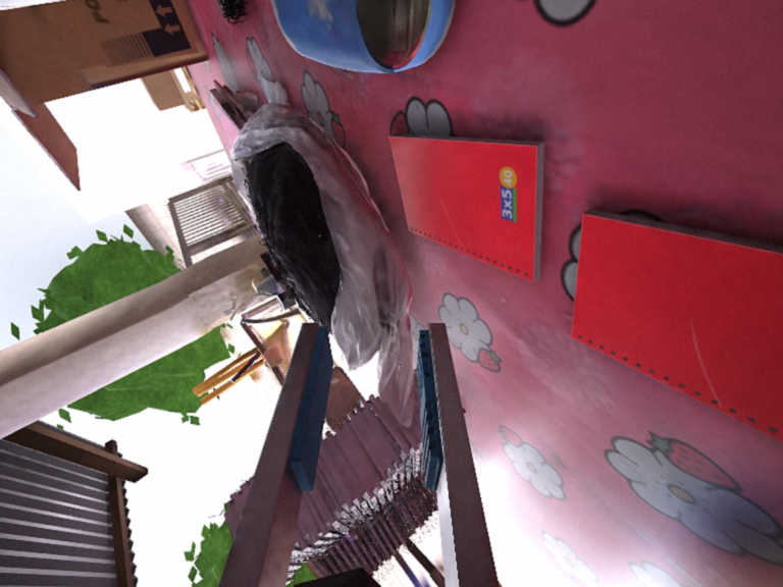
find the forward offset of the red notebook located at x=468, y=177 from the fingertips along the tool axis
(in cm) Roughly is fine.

Approximately 12 centimeters

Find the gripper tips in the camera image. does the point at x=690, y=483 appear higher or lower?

Lower

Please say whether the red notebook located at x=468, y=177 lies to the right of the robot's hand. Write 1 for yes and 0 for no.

1

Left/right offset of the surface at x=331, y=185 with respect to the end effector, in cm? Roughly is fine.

5 centimeters left

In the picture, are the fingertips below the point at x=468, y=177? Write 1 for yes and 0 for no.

1

